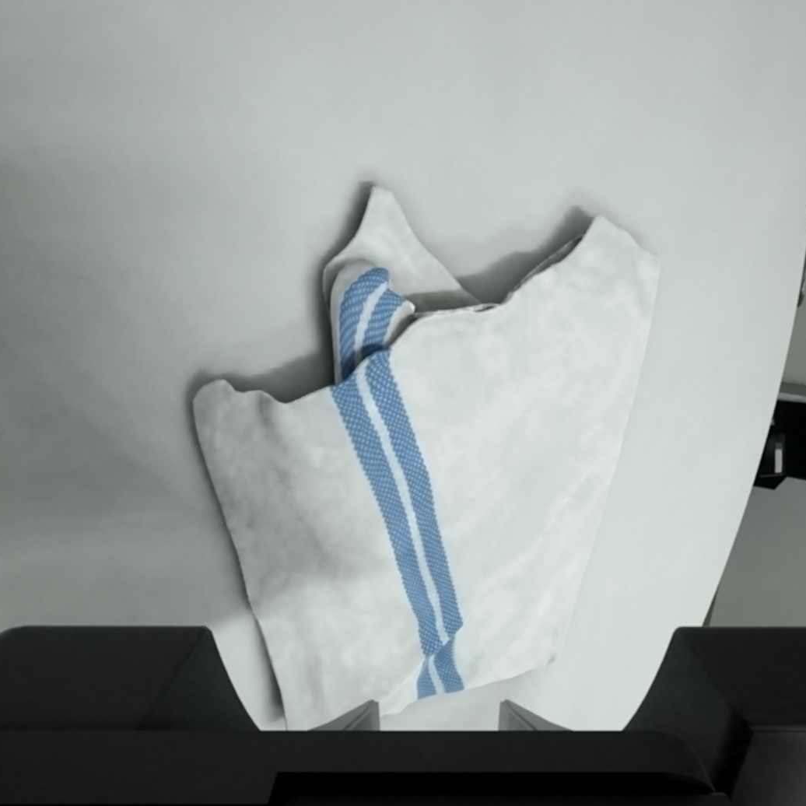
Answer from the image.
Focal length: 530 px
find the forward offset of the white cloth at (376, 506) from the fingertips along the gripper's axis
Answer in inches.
About 2 in, forward only.
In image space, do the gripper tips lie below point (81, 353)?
Yes.
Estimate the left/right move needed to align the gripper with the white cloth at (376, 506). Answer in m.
Roughly 0.02 m left for the white cloth at (376, 506).
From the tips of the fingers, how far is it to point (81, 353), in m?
0.13 m, roughly.
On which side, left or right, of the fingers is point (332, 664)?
Left for point (332, 664).
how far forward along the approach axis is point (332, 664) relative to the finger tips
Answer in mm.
Approximately 39 mm.
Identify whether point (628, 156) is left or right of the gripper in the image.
Right!
